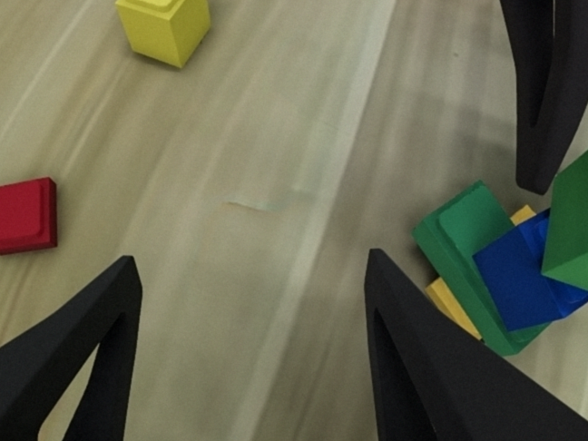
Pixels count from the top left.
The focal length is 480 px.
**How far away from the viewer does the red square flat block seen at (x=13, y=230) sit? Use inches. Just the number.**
7.4

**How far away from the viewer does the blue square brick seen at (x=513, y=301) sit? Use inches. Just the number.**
5.9

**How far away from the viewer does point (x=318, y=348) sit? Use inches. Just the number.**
7.7

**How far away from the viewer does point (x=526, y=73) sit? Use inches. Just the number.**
4.4

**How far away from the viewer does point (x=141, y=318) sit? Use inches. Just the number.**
7.7

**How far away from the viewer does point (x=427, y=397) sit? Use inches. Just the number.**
2.9

